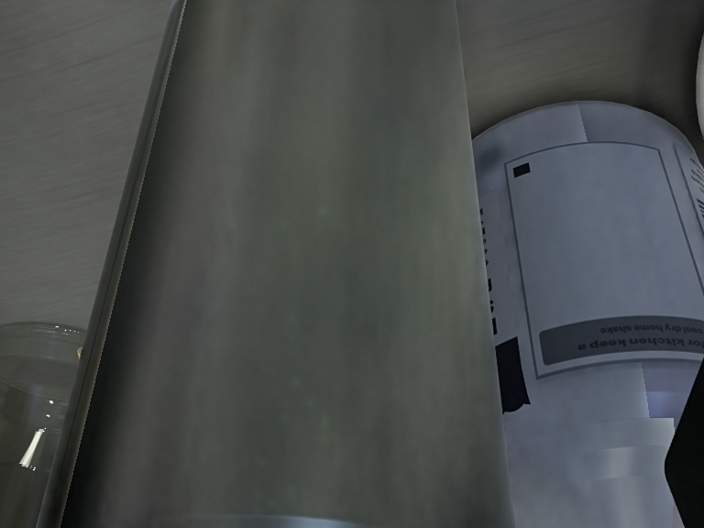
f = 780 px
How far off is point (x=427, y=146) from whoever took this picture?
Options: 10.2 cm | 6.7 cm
10.2 cm
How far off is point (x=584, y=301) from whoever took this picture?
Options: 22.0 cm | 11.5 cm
22.0 cm
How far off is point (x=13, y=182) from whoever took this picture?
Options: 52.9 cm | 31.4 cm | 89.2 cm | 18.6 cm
31.4 cm
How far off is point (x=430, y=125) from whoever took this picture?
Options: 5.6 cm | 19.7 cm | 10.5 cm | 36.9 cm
10.5 cm
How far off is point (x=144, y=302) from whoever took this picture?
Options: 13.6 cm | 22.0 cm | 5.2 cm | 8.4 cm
8.4 cm
